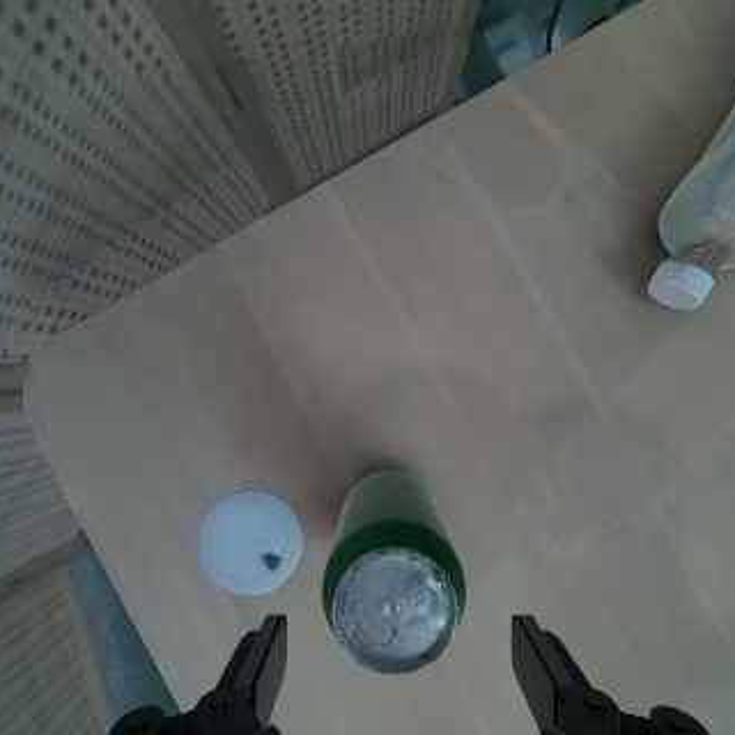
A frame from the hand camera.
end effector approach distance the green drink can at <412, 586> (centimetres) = 1
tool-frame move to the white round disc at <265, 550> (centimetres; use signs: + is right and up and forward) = [-9, -2, 12]
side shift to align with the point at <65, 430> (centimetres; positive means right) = -23
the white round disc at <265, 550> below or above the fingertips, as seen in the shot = above
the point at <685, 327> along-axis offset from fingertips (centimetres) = 12
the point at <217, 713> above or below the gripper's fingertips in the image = below
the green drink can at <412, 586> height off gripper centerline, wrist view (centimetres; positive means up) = 1
